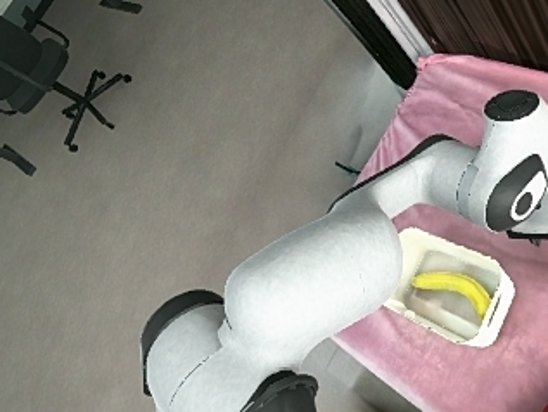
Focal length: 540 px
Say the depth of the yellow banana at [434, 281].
107.0cm
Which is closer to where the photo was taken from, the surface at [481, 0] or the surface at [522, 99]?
The surface at [522, 99]
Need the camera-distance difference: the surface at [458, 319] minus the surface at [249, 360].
53.3cm
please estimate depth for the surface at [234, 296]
51.0cm
